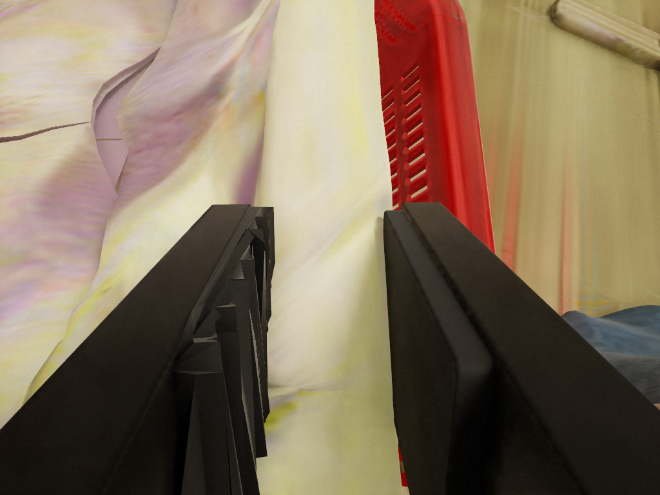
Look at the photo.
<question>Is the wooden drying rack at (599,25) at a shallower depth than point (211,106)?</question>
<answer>No.</answer>
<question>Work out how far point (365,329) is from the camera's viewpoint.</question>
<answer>7.3 centimeters.</answer>
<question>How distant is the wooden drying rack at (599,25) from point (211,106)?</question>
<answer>39.4 centimeters.</answer>
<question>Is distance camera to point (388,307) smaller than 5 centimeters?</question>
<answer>No.</answer>
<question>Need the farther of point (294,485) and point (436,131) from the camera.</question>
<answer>Point (436,131).</answer>
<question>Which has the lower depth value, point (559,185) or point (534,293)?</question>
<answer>Point (534,293).</answer>
